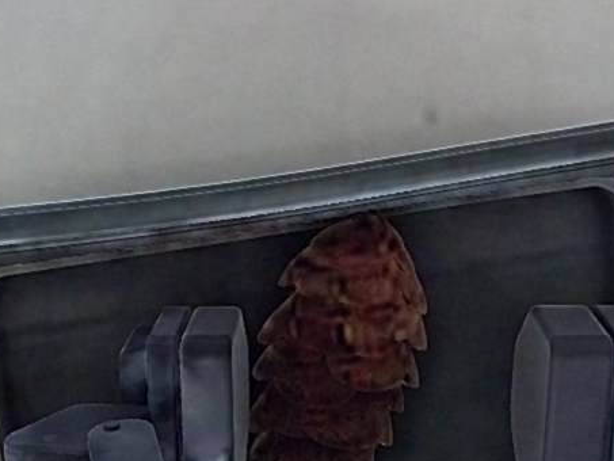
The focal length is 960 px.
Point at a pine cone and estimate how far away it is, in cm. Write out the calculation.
Position in the image: (340, 373)
Edge pixels: (265, 350), (418, 374)
Apparent size = sqrt((418 - 265)^2 + (374 - 350)^2) = 155 px
Actual size: about 3.2 cm
Distance = focal length * actual size / apparent size = 960 * 3.2 / 155 = 19.8 cm
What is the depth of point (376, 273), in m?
0.19
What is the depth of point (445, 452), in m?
0.22
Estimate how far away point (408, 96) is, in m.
0.22
